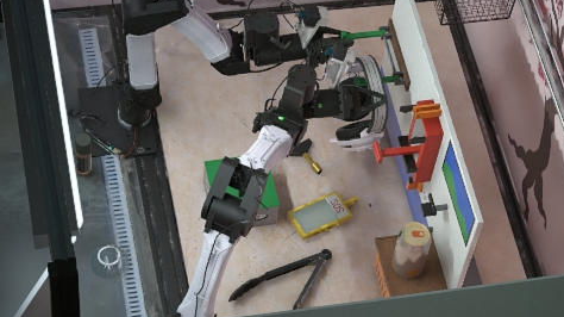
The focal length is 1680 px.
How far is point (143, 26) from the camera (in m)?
3.27
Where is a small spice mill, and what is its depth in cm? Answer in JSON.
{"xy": [86, 153], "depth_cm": 343.6}
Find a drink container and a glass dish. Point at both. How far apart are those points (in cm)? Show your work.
Drink container: pixel (408, 252), depth: about 325.5 cm
Glass dish: pixel (106, 262), depth: about 337.1 cm
Difference in the image plane: about 60.6 cm
Depth difference = 337.1 - 325.5 = 11.6 cm
Distance = sqrt(difference in the image plane^2 + depth difference^2) = sqrt(60.6^2 + 11.6^2) = 61.7 cm
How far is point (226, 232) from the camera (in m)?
3.12
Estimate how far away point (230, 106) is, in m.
3.65
